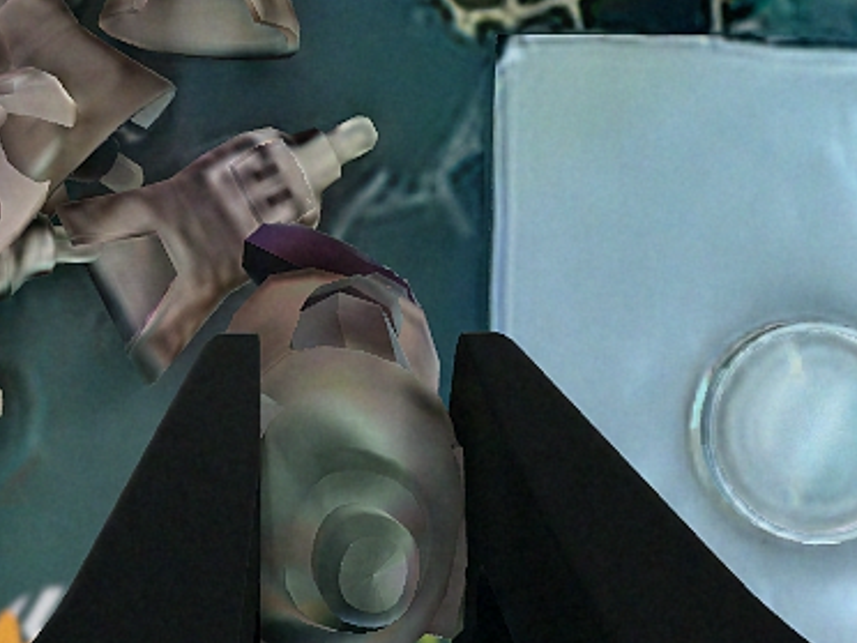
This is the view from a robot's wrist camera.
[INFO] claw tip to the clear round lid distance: 15.3cm
